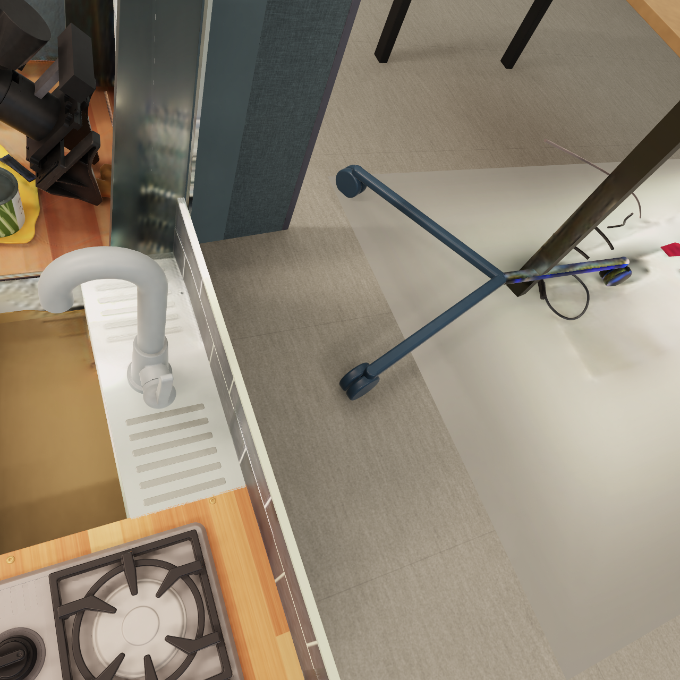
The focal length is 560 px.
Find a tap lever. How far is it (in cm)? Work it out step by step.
Pixel: (152, 395)
Edges: (156, 378), (162, 408)
Size in the image = √((162 - 156)² + (408 - 378)²) = 31 px
Actual size ≈ 3.3 cm
Depth = focal length × actual size / size in the image = 560 × 3.3 / 31 = 59.6 cm
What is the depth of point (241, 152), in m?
1.248
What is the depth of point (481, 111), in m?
2.175
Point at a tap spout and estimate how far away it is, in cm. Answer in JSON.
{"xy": [60, 274], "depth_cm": 45.3}
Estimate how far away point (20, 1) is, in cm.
57.6
